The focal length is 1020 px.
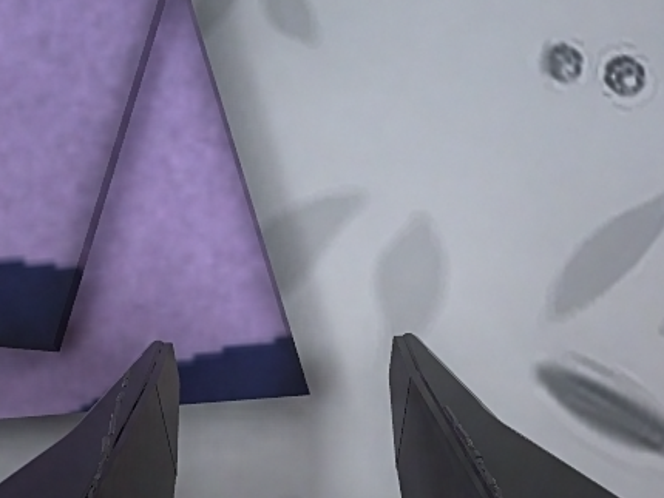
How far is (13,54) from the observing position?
175 millimetres

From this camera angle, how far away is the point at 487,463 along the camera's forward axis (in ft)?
0.331

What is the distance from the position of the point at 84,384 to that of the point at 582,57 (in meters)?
0.118

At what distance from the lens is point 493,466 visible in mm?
100

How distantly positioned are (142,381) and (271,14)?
0.096 m

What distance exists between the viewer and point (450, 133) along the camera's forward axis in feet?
0.666

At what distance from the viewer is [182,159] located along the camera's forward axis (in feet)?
0.600

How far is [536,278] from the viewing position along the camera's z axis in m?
0.203

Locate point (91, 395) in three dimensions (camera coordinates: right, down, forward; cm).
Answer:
(-4.1, 2.5, 17.8)

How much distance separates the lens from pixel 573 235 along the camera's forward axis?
0.672ft

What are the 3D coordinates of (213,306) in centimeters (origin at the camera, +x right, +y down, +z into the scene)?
(-2.1, 1.0, 18.1)

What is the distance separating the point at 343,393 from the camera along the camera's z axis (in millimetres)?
194

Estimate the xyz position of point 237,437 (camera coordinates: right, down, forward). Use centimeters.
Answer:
(-1.7, 3.4, 19.0)

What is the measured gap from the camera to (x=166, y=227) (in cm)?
18.1
